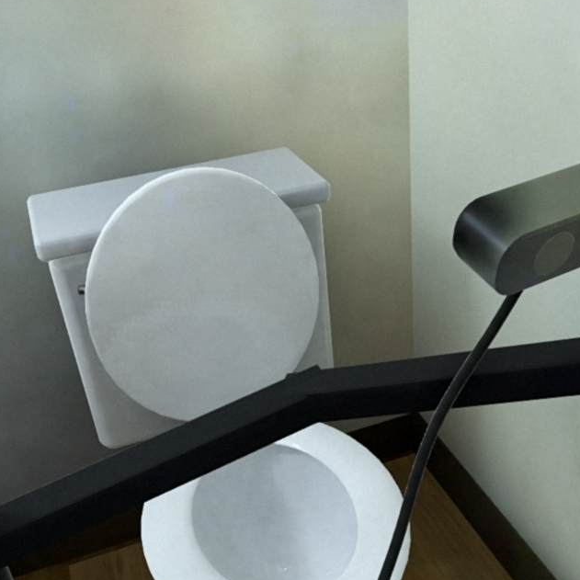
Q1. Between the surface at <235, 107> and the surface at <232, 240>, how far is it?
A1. 0.3 metres

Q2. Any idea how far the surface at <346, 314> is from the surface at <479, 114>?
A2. 0.5 metres

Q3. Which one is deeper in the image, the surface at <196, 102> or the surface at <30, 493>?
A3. the surface at <196, 102>

